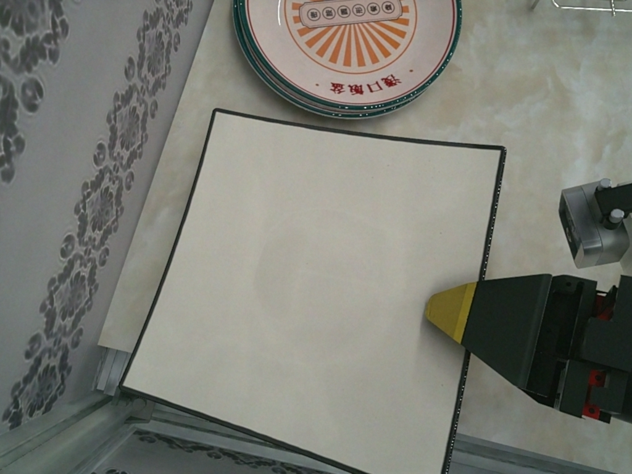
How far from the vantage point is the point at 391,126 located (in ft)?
1.307

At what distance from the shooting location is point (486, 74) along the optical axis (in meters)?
0.418

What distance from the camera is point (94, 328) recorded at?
32.7cm

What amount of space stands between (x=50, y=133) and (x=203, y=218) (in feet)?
0.402

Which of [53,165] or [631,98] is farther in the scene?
[631,98]

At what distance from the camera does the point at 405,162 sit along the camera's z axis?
0.966ft

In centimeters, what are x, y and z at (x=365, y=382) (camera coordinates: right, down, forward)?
(3.1, 9.0, 26.6)

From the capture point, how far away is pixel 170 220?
0.362m

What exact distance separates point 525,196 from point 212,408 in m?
0.329

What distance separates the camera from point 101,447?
31.6 cm

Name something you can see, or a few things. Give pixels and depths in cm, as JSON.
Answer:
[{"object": "white square plate", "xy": [287, 305], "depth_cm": 29.5}, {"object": "silver wire dish rack", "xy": [577, 8], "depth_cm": 40.5}]

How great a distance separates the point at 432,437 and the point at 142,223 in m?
0.273

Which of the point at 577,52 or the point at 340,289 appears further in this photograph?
the point at 577,52

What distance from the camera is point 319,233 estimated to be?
0.996ft

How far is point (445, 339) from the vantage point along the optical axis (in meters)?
0.259

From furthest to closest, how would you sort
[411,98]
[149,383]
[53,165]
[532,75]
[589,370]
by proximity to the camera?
[532,75]
[411,98]
[149,383]
[53,165]
[589,370]

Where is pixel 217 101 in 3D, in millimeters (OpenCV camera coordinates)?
(-88, -121, 383)

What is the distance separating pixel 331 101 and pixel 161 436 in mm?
334
